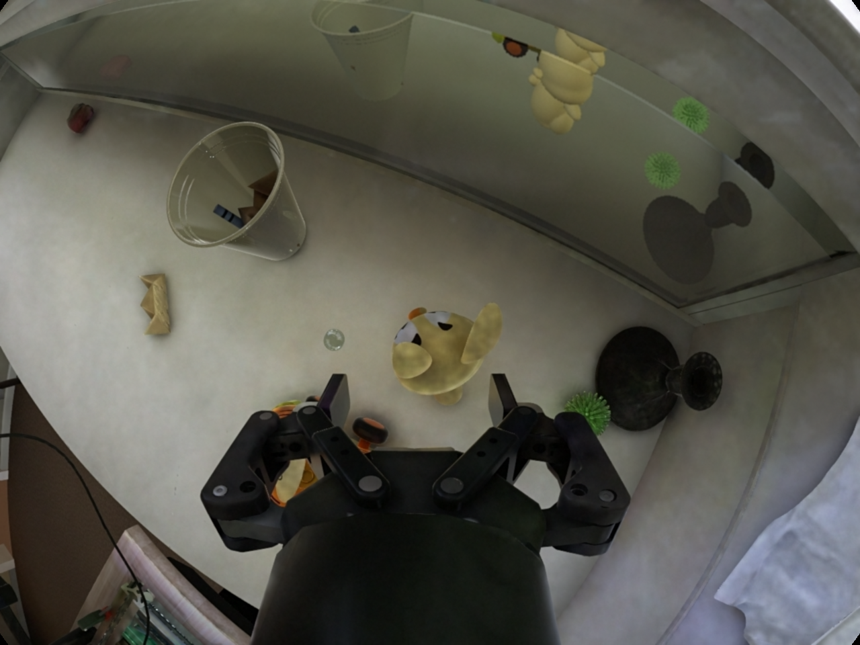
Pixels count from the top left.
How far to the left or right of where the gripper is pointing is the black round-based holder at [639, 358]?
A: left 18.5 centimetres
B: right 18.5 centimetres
B
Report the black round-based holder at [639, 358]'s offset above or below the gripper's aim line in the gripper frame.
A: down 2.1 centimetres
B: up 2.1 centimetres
A
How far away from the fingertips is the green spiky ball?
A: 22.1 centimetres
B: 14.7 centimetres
B
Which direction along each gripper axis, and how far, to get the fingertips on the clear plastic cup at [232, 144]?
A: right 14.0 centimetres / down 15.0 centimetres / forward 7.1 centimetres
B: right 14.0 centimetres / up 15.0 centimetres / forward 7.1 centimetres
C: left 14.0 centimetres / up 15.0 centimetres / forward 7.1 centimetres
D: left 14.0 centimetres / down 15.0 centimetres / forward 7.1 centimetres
C
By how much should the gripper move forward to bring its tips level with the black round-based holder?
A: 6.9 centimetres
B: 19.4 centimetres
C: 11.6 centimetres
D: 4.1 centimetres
A
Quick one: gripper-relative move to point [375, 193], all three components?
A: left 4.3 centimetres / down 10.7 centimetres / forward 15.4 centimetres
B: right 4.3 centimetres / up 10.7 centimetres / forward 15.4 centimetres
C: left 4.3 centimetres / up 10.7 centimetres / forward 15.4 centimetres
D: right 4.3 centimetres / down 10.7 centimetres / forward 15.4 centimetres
C
